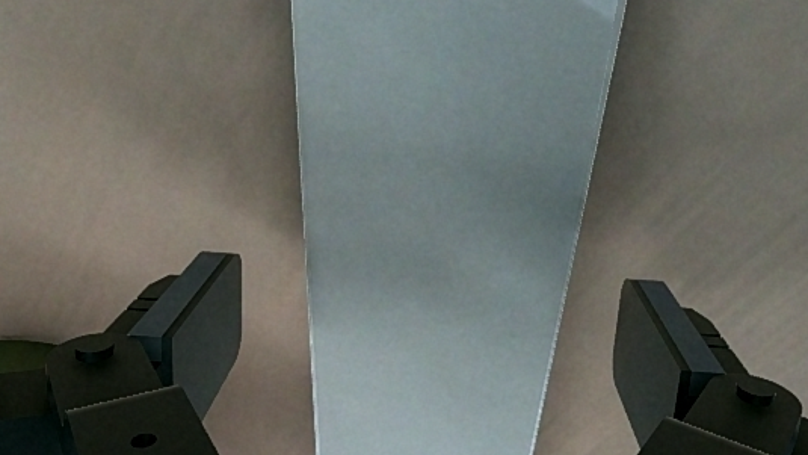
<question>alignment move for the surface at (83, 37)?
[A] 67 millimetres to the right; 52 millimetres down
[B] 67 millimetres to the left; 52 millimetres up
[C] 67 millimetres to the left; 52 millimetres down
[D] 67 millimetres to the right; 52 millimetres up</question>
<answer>[B] 67 millimetres to the left; 52 millimetres up</answer>
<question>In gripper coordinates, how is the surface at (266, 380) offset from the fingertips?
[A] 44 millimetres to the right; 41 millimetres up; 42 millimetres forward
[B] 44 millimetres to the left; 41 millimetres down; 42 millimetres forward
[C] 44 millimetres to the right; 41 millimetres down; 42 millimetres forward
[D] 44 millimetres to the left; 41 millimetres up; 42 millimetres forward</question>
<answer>[B] 44 millimetres to the left; 41 millimetres down; 42 millimetres forward</answer>
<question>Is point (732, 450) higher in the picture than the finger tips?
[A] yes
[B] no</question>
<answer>[B] no</answer>
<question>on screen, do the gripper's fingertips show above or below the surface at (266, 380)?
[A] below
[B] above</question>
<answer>[B] above</answer>
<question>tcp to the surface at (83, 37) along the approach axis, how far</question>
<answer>8 millimetres</answer>
